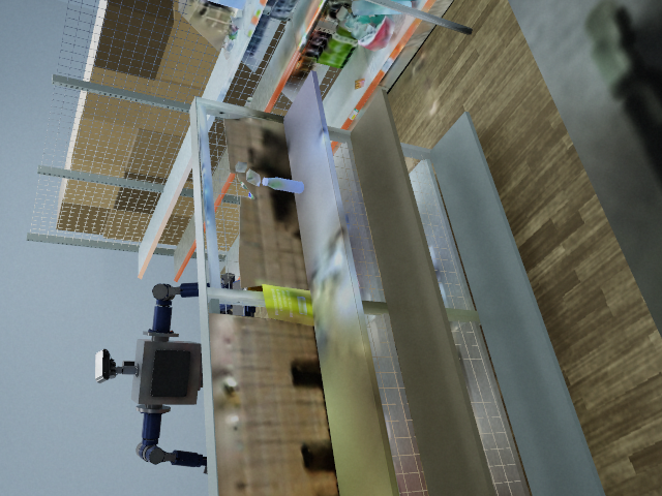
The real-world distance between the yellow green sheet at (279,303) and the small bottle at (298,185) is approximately 0.51 metres.
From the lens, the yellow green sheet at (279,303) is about 2.25 metres away.
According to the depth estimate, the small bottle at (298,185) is 2.50 metres from the camera.
